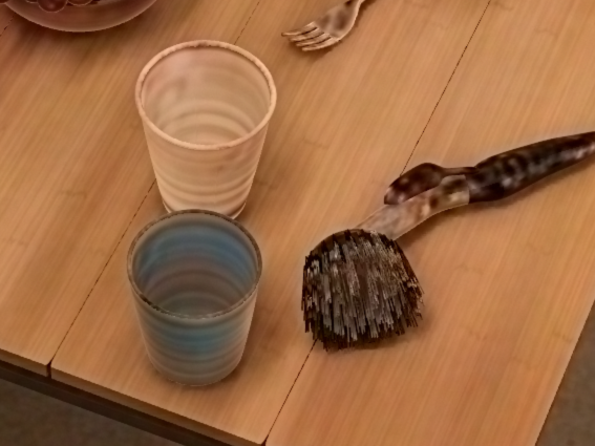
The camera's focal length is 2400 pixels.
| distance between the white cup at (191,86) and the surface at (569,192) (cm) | 26 |
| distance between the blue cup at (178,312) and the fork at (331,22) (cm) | 27 |
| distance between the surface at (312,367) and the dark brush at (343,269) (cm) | 7 |
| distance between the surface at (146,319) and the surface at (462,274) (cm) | 23 |
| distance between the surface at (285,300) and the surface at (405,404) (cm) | 11 |
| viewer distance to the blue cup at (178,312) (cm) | 153 |
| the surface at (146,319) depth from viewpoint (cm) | 145 |
